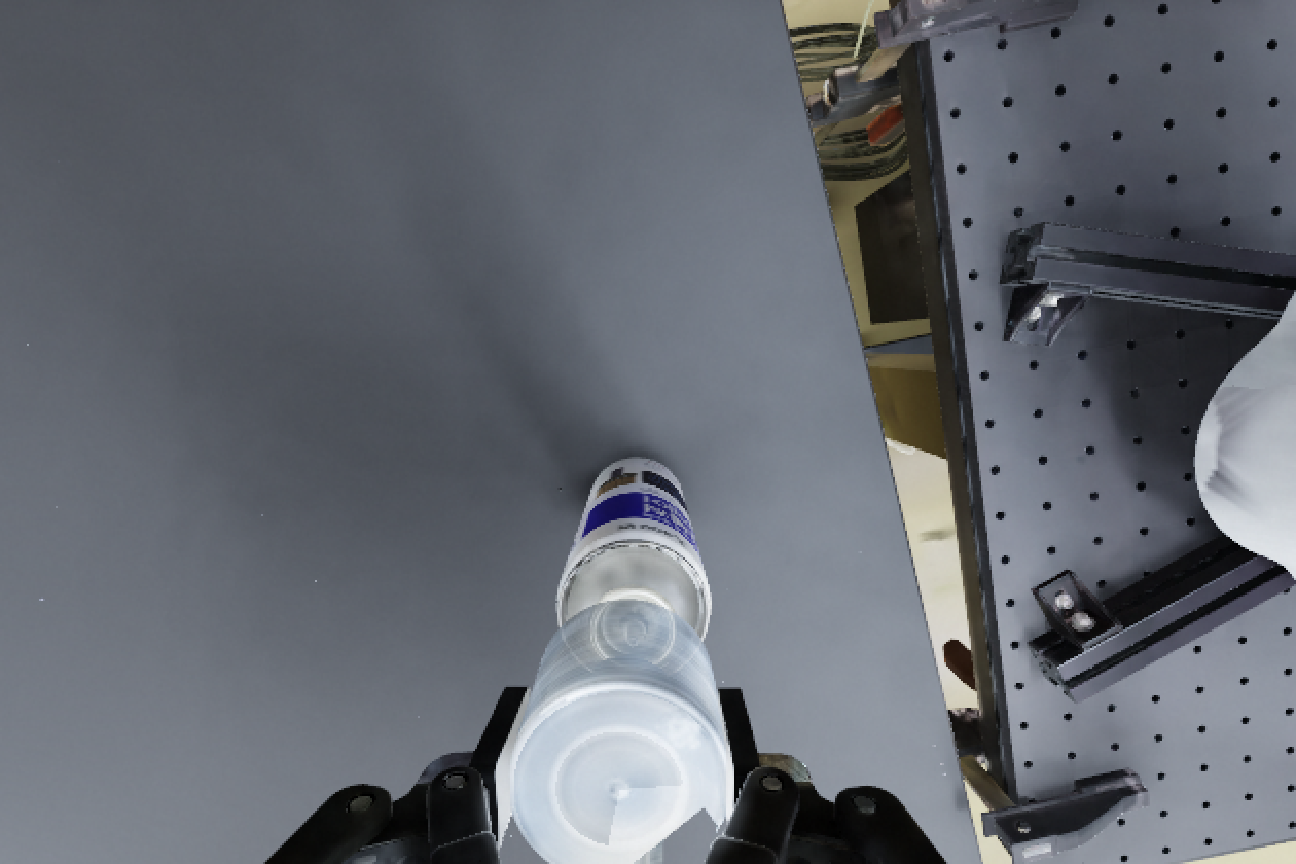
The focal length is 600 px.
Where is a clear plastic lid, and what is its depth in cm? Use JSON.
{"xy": [577, 805], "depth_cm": 15.4}
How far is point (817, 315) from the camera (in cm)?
37.5
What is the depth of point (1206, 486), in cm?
32.1
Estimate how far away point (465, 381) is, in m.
0.38
